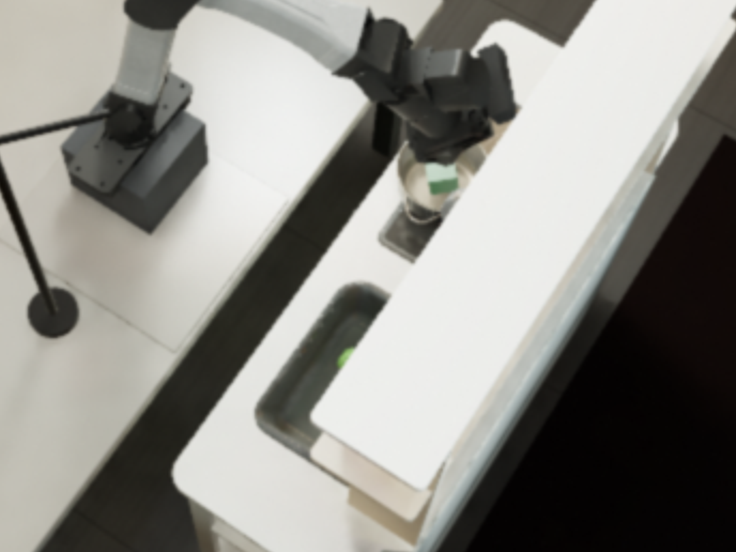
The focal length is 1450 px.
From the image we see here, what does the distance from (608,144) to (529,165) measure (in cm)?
8.6

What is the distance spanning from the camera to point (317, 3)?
156.1cm

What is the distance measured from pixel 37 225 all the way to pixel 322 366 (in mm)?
460

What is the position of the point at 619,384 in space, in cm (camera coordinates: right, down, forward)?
(40.7, 17.5, 241.0)

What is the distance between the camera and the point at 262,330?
2420 mm

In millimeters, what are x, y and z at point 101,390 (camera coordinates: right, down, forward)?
(-355, 153, 1912)

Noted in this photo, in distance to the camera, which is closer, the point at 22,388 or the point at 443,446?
the point at 443,446

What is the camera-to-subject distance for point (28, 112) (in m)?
2.073

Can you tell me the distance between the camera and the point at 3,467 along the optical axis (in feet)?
6.113

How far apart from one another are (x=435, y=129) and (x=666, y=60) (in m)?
0.291

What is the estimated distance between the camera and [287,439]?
1765 millimetres

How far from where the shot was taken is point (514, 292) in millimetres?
1428

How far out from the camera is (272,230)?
2.020 metres

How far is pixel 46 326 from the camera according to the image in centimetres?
193.1

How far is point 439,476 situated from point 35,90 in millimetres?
980

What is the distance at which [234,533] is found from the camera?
1911mm

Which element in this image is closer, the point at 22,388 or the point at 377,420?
the point at 377,420

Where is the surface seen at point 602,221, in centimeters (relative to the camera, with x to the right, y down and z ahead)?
(25.6, -6.0, 161.6)

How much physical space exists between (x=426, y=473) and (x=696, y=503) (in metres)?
1.103

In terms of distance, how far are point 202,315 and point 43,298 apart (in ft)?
0.710
